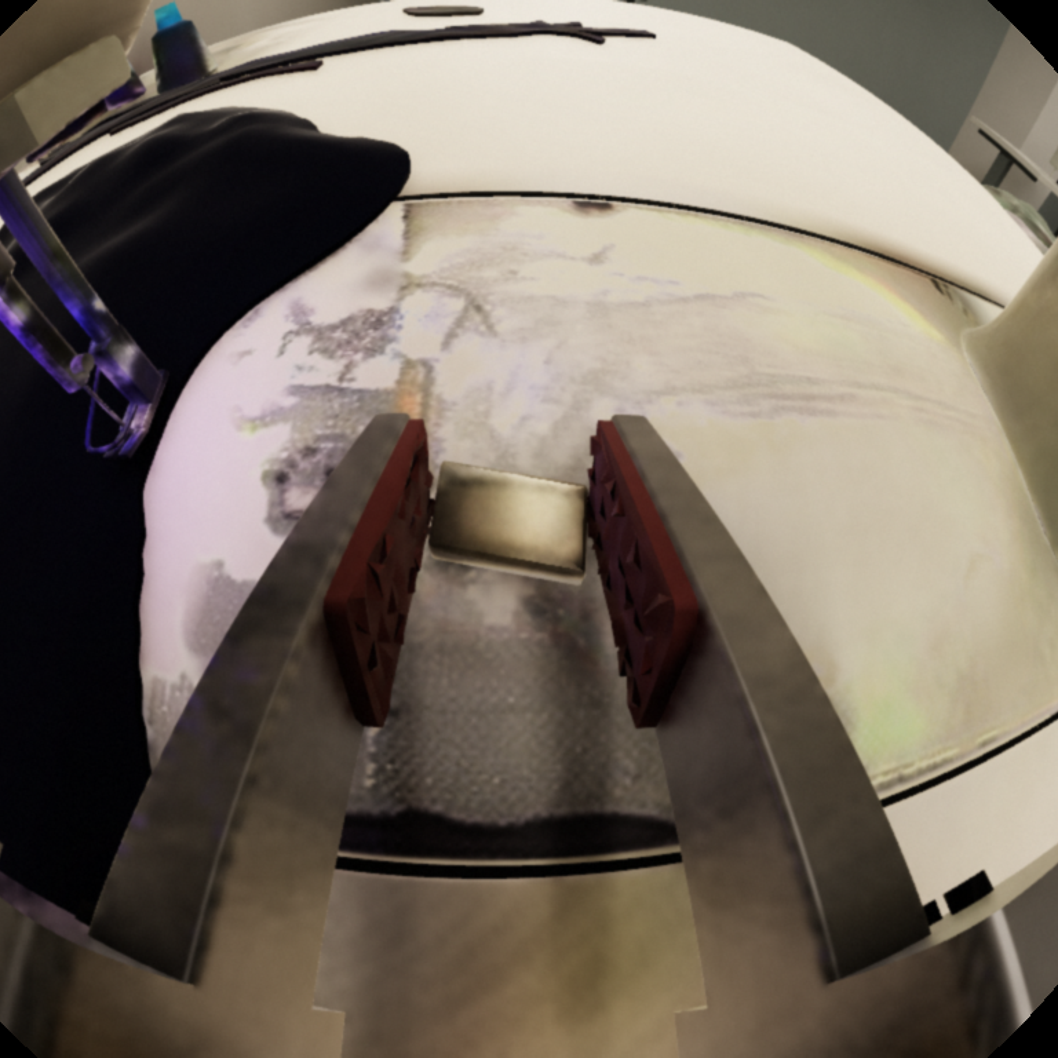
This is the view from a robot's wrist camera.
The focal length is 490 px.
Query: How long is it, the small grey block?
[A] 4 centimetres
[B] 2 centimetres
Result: [B] 2 centimetres
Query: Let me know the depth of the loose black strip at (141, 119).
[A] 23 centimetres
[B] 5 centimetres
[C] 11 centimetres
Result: [A] 23 centimetres
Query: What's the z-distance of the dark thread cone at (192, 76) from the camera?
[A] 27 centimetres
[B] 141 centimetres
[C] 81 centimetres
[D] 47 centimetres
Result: [A] 27 centimetres
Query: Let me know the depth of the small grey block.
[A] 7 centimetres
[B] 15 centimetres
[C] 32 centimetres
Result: [A] 7 centimetres
